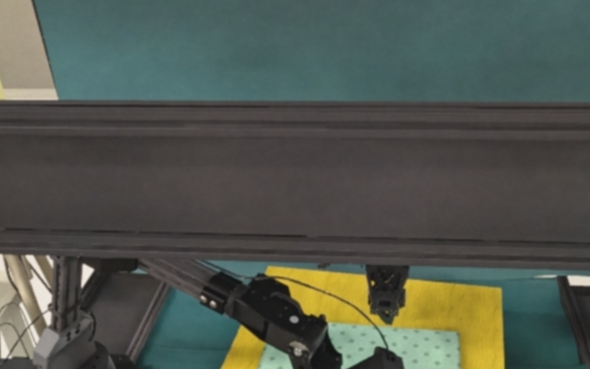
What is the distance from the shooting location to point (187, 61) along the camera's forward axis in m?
1.245

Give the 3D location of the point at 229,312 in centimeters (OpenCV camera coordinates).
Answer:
(-8.0, 15.5, 78.6)

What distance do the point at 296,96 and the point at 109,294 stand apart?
60.3 cm

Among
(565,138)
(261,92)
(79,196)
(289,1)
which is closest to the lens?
(565,138)

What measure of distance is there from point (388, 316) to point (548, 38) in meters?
0.579

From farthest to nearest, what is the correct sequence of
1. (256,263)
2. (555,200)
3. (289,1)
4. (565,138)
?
(256,263)
(289,1)
(555,200)
(565,138)

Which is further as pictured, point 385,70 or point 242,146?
point 385,70

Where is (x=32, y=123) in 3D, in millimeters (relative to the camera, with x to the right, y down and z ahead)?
(-185, -42, 473)

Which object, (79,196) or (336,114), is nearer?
(336,114)

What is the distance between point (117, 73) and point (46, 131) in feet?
2.738

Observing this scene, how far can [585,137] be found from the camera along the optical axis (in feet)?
1.356

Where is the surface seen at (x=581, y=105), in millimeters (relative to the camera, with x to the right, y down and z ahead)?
(187, -52, 417)

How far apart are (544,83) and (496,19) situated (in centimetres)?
15.4

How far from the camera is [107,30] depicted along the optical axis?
48.48 inches

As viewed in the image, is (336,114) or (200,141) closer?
(336,114)

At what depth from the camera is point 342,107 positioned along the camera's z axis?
44.3 centimetres

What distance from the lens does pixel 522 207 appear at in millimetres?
455

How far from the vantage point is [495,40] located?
1175 mm

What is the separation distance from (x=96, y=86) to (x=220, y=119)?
917 millimetres

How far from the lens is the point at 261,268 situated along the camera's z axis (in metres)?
1.430

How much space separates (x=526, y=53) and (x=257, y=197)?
86.7 centimetres

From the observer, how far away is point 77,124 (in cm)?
46.8

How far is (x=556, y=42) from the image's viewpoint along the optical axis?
1163mm
